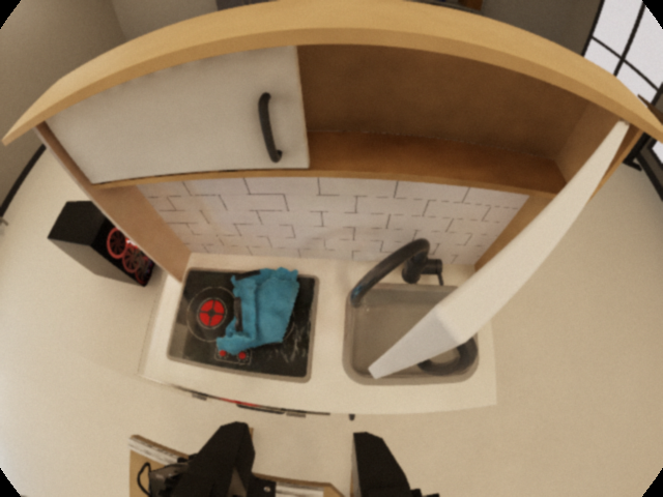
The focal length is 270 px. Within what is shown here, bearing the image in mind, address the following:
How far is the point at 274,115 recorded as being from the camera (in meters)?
0.189

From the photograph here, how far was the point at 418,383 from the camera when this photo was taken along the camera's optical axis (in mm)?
398

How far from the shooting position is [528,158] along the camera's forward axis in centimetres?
25.1

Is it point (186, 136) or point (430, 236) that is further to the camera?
point (430, 236)

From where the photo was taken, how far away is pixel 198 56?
10.4cm

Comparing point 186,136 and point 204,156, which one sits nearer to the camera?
point 186,136

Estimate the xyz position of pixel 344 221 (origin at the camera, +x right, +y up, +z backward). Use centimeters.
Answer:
(2.0, 4.1, -41.2)

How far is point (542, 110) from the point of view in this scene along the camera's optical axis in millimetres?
202

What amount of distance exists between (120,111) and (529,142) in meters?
0.422

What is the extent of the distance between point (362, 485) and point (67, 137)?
0.381m

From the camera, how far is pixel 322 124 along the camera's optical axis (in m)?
0.263

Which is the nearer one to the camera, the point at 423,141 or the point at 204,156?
the point at 204,156

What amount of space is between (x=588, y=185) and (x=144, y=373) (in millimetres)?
628

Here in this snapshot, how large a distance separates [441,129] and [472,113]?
0.039 meters

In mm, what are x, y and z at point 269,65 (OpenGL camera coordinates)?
(-41, 122, -152)

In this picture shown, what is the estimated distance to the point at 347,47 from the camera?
0.187 meters

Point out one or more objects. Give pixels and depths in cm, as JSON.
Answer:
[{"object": "blue fabric", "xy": [266, 299], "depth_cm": 44.4}, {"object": "cupboard door", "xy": [448, 317], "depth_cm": 4.4}]

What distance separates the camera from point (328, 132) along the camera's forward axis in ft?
0.882
